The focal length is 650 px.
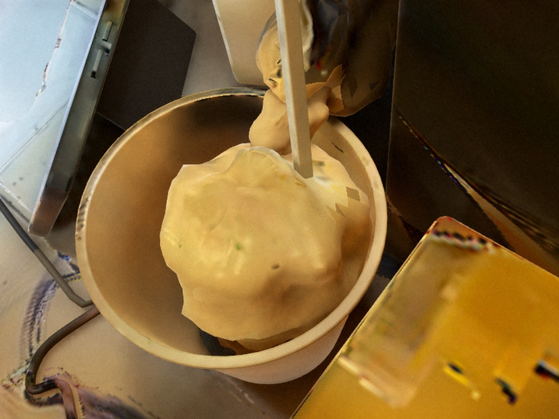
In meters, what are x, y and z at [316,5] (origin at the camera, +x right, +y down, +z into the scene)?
(0.009, -0.051, 0.162)

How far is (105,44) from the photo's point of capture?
245 millimetres

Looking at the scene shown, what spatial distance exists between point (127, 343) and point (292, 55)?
0.166 metres

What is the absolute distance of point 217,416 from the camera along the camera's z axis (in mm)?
241

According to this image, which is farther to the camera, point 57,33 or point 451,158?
point 57,33

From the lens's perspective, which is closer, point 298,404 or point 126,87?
point 298,404

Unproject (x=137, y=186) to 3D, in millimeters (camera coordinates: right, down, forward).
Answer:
(-44, -7, 202)

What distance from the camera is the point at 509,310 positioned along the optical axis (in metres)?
0.141

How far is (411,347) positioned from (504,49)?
0.064 m

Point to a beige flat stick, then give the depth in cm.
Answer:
(295, 48), 12.8 cm

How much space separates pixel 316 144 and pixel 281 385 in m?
0.098

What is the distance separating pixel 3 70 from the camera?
12.87 inches

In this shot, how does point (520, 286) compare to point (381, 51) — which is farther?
point (381, 51)

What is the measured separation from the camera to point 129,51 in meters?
0.285

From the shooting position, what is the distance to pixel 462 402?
0.440 ft

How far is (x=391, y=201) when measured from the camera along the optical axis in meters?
0.212

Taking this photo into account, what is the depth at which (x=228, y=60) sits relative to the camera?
0.314m

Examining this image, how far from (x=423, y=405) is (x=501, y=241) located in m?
0.068
